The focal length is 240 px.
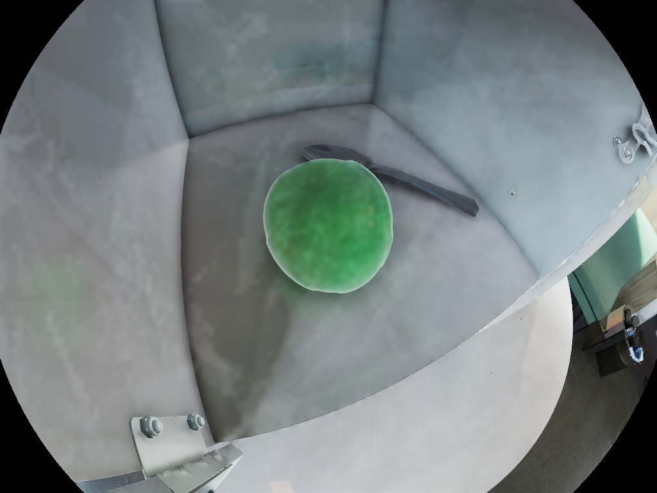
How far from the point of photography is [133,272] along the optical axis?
2.95 inches

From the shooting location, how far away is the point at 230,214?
6.21 inches

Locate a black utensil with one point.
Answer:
[321, 149]

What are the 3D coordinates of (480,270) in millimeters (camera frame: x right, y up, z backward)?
(102, -16, -138)

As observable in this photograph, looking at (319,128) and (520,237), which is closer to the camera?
(520,237)

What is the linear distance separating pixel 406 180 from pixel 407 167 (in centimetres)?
3.0

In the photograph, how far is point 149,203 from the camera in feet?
0.342

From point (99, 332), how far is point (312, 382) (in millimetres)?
91

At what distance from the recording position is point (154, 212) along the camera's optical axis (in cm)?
11.0

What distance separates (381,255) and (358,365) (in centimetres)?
5.5

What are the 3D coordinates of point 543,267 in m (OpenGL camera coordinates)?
(0.164, -0.016, -0.130)

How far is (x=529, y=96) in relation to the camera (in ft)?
0.321

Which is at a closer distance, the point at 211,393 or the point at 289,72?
the point at 211,393

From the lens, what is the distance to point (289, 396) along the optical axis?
96 mm

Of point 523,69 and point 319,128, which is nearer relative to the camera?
point 523,69

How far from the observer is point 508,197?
14.9cm

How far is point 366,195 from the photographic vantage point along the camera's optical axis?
0.093m

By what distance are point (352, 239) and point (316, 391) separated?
0.237 ft
